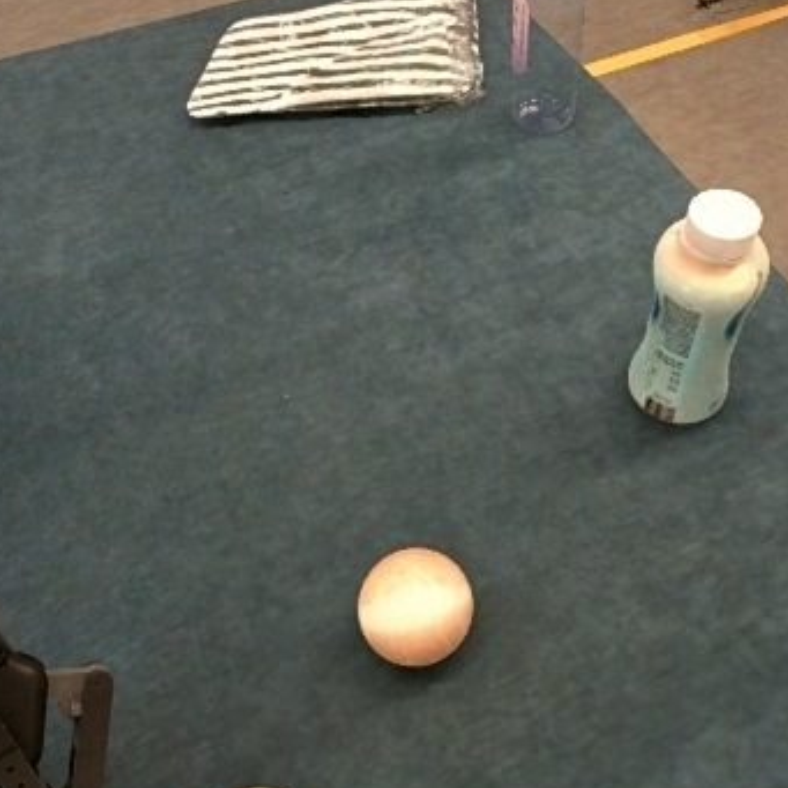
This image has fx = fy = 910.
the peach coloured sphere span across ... 6.1 cm.
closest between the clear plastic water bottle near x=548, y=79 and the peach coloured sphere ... The peach coloured sphere.
